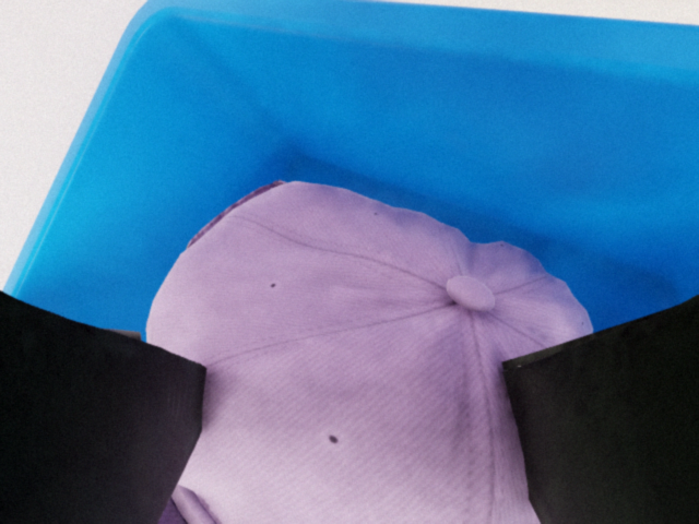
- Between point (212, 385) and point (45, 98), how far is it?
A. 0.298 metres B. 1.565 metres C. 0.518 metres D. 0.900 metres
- A
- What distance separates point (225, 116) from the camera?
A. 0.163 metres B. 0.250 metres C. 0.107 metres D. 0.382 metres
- B
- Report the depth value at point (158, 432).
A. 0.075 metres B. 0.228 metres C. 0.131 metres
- A
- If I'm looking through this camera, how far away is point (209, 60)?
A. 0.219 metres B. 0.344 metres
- A
